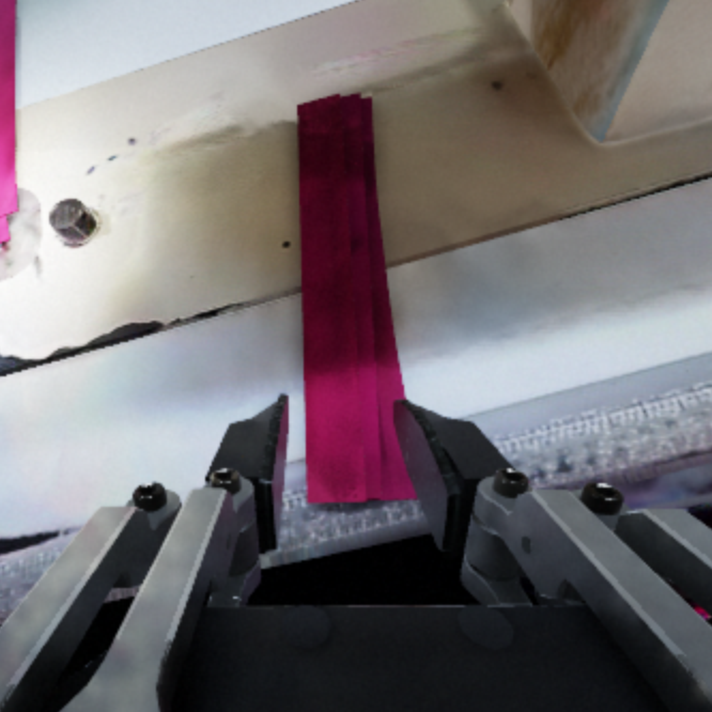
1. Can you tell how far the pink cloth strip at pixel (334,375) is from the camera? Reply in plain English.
The image puts the pink cloth strip at pixel (334,375) at a depth of 0.163 m.
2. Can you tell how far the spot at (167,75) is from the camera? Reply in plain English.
The range from the camera to the spot at (167,75) is 0.253 m.
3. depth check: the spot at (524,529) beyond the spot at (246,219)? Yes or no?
No.
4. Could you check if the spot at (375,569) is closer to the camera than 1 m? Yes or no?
Yes.
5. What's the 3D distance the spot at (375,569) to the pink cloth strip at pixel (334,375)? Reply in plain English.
The distance separating the spot at (375,569) and the pink cloth strip at pixel (334,375) is roughly 0.781 m.
